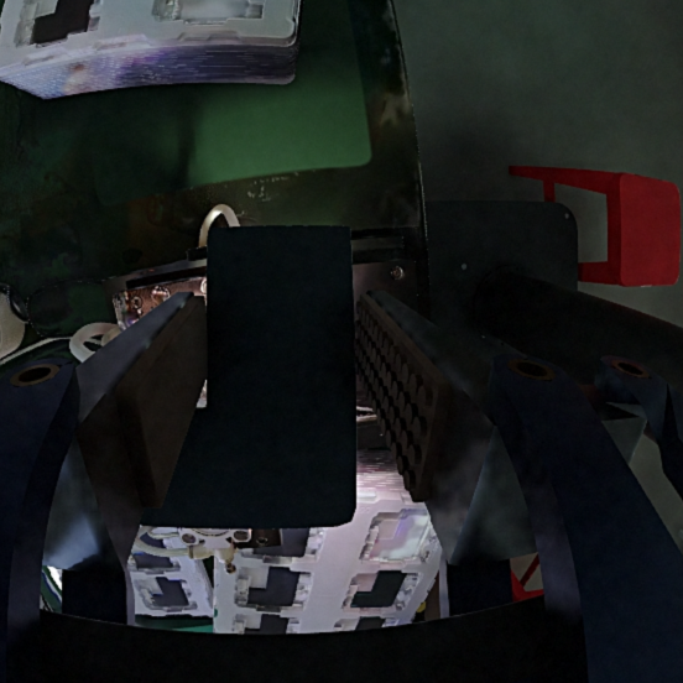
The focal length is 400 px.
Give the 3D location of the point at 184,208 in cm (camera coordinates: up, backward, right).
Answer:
(13.8, -37.1, -15.5)

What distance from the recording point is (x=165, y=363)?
0.058m

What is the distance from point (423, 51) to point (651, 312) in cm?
138.8

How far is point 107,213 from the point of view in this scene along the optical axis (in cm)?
35.7

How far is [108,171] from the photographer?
13.58 inches

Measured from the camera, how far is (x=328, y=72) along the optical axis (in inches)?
13.91

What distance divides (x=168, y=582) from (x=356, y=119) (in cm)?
66.7

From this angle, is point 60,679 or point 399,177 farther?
point 399,177

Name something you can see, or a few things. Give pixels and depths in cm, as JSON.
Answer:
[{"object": "red stool", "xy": [642, 243], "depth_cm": 81.0}]

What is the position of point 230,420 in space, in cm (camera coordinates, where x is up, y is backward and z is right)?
(-1.9, -9.6, -2.7)

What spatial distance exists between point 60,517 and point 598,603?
0.165 ft

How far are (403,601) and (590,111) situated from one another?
1.635 metres

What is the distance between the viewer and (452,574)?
46 millimetres

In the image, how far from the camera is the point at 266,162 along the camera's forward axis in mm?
372

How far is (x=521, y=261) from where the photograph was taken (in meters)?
0.869

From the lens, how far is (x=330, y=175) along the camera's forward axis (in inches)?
15.17

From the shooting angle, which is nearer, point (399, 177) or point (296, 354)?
point (296, 354)

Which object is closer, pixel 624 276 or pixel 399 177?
pixel 399 177
